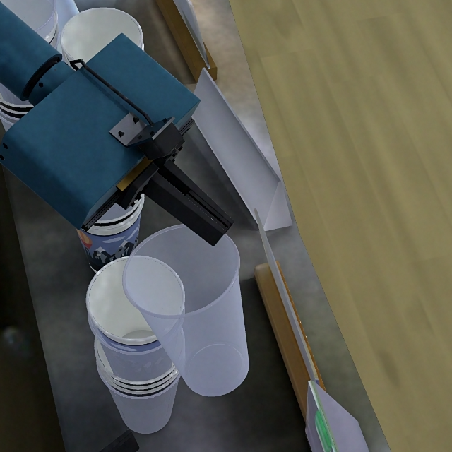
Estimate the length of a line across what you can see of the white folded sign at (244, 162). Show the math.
Actual span ≈ 23.4 cm
Opposite edges: (196, 84), (284, 227)
Apparent span = sqrt((284 - 196)^2 + (227 - 84)^2) = 168 px
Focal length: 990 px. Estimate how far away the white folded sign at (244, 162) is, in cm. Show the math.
Distance = focal length * actual span / apparent span = 990 * 23.4 / 168 = 137.9 cm
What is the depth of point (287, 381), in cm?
115.3
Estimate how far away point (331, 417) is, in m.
1.00
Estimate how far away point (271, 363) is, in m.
1.17
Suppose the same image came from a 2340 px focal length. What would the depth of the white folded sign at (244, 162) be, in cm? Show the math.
Distance = focal length * actual span / apparent span = 2340 * 23.4 / 168 = 325.9 cm
